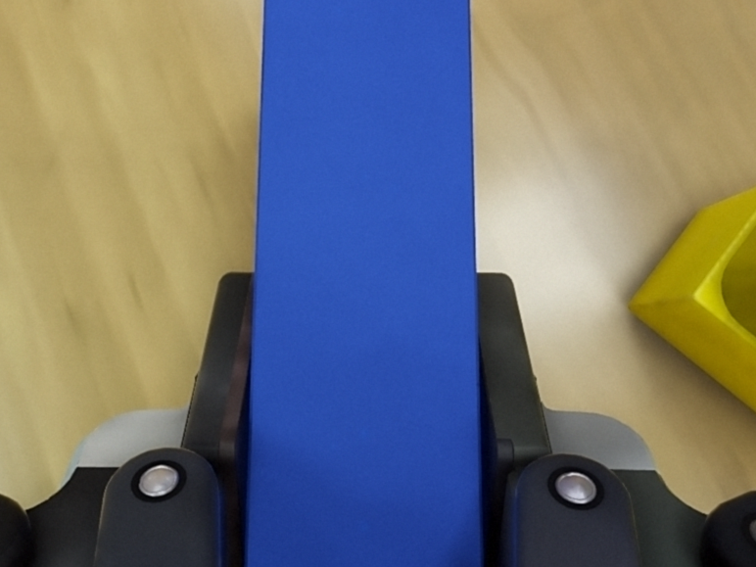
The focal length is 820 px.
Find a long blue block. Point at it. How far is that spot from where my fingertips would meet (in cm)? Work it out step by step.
Where the fingertips would meet: pixel (361, 329), depth ≈ 13.1 cm
Long blue block: pixel (402, 447), depth ≈ 9.8 cm
Ahead = object depth - fingertip depth = 9.8 - 13.1 = -3.3 cm
Right of the fingertips ≈ 0.5 cm
Down from the fingertips ≈ 0.8 cm
Total distance = sqrt(ahead^2 + right^2 + down^2) = sqrt((-3.3)^2 + 0.5^2 + 0.8^2) = 3.4 cm
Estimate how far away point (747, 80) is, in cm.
20.3
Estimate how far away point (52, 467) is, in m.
0.184
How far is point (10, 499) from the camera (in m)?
0.084
